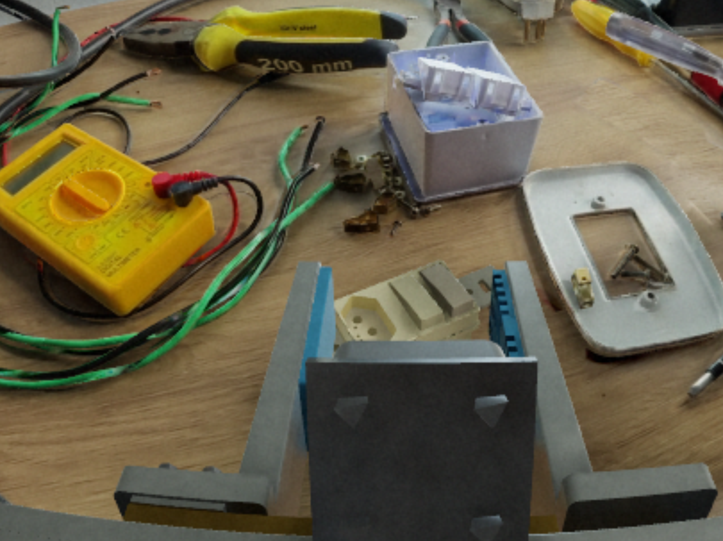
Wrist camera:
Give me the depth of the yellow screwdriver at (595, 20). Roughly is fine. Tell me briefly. 52 cm or so.
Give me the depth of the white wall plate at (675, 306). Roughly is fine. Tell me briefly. 34 cm or so.
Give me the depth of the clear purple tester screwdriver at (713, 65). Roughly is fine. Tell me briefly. 37 cm or so.
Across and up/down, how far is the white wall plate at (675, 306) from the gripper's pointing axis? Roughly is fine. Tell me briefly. Move the gripper 14 cm right and 9 cm down.
